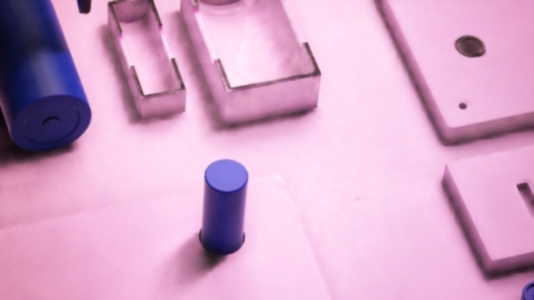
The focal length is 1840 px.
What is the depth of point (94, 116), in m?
0.734
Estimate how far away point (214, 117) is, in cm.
73.7
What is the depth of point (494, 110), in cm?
73.7
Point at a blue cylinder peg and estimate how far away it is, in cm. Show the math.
Pixel: (215, 235)
Opposite edges: (202, 205), (245, 208)
Size in pixels = sqrt((245 - 202)**2 + (208 - 205)**2) = 43 px
Physical size ~ 1.5 cm
Depth = focal length * physical size / size in pixels = 1840 * 1.5 / 43 = 64.2 cm
